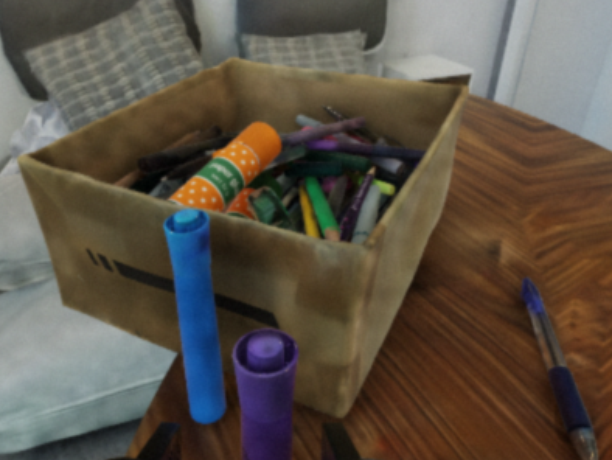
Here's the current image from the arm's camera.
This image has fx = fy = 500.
How much left-right adjustment before the fingers are lined up with the patterned pencil @ (367, 179)? Tell me briefly. Answer: Approximately 0.074m right.
Please state the horizontal and vertical adjustment that aligns the gripper's axis with the orange glue stick @ (216, 181). Answer in a sentence. Answer: It needs 0.023m left and 0.113m up.
Across and up/down, how far is the purple pen @ (418, 154) from where the TCP is pointing? Answer in a sentence. Answer: The move is 0.117m right and 0.144m up.
Along the hand's own axes, what displacement gets it to the blue broad marker @ (198, 313)? Tell me briefly. Answer: Approximately 0.024m left, 0.042m up and 0.046m forward.
Estimate how far from the lens the purple pen @ (418, 154) is. Answer in a sentence. Answer: The camera is 0.366m from the purple pen @ (418, 154).
Along the approach direction, how far is the patterned pencil @ (367, 179) past the fingertips? Tell me briefly. Answer: 0.168m in the pointing direction.
